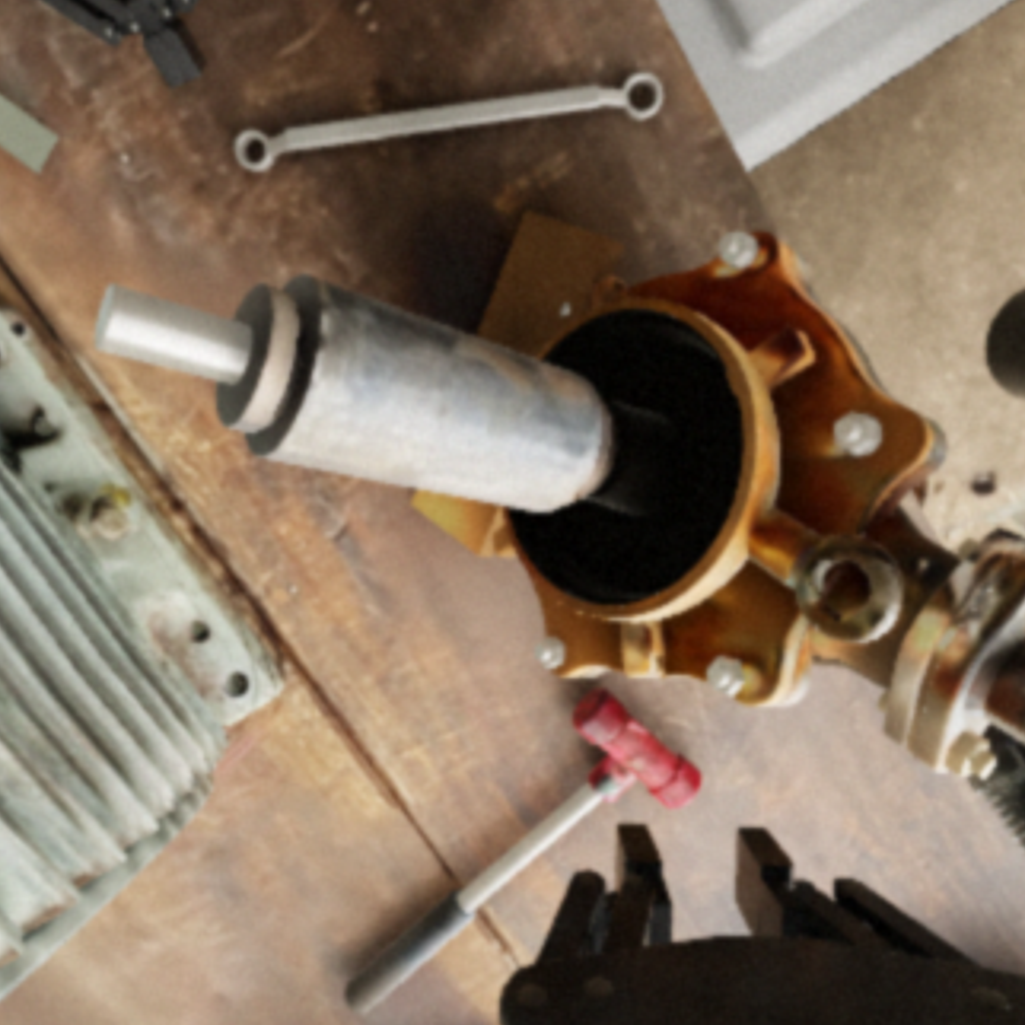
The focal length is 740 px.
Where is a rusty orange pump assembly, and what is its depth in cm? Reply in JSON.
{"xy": [746, 510], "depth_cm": 24.8}
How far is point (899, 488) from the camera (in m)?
0.249
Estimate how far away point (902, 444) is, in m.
0.242
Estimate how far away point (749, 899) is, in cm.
16.7
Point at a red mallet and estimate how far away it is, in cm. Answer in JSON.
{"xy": [447, 918], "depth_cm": 48.7}
